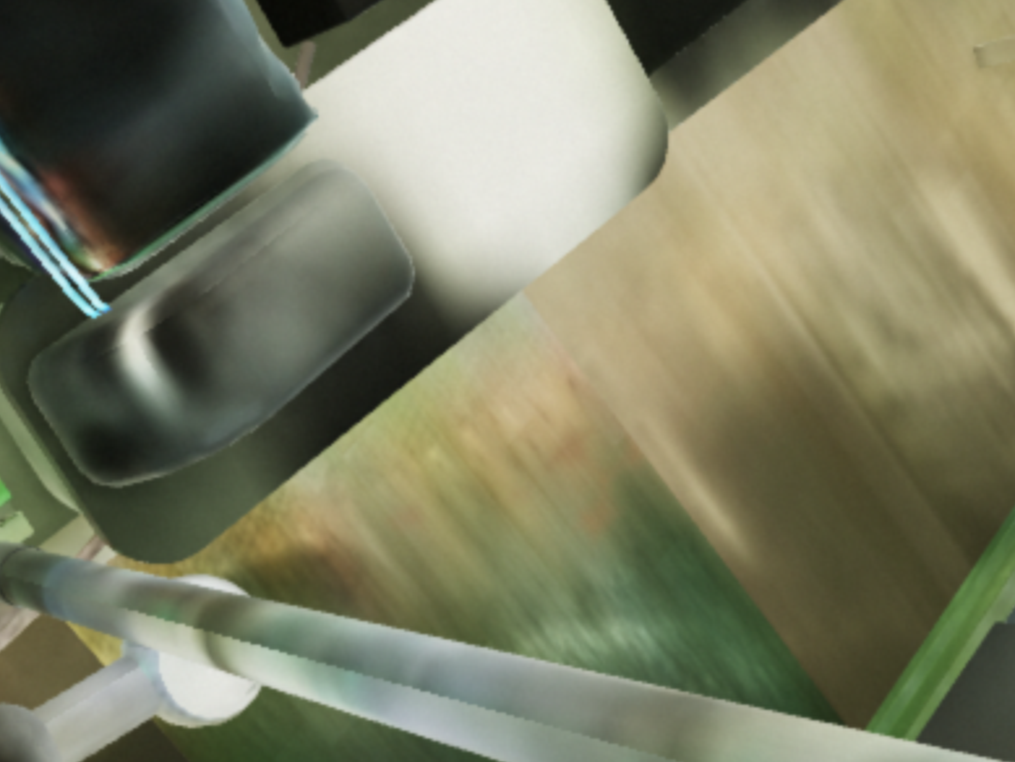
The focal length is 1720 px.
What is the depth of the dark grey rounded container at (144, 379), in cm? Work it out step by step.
Physical size: about 19.4 cm
Edge pixels: (65, 449), (388, 219)
Apparent size = sqrt((388 - 65)^2 + (449 - 219)^2) = 397 px
Depth = focal length * physical size / apparent size = 1720 * 19.4 / 397 = 84.1 cm
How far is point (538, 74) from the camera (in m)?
1.00
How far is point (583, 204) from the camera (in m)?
1.01
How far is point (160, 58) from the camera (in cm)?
77.6
